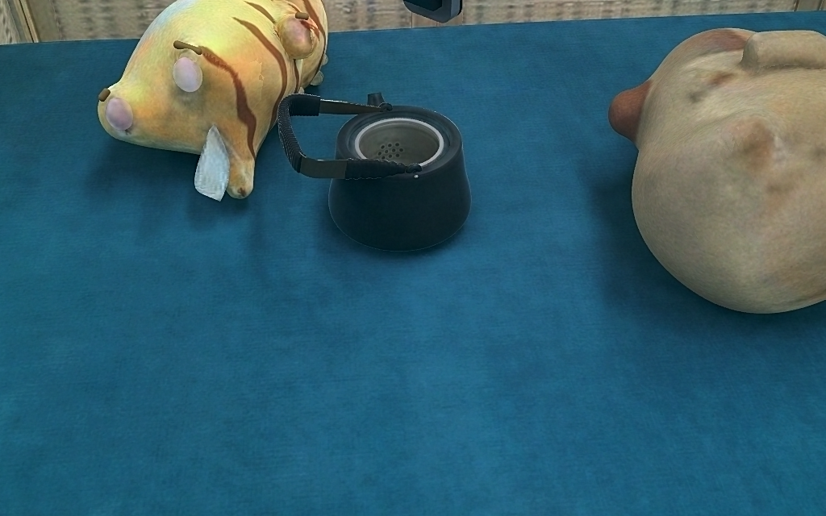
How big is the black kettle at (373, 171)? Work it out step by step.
Real size ≈ 10.7 cm
Endpoints: (301, 173), (466, 170)
Size in the image = sqrt((466 - 301)^2 + (173 - 170)^2) = 165 px
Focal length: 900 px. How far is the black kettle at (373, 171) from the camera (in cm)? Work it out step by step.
Depth = focal length * real size / size in the image = 900 * 10.7 / 165 = 58.4 cm
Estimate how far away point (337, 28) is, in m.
1.139
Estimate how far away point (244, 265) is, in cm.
56.8
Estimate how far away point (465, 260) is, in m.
0.571
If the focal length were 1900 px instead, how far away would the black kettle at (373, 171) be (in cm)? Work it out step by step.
Depth = focal length * real size / size in the image = 1900 * 10.7 / 165 = 123.2 cm
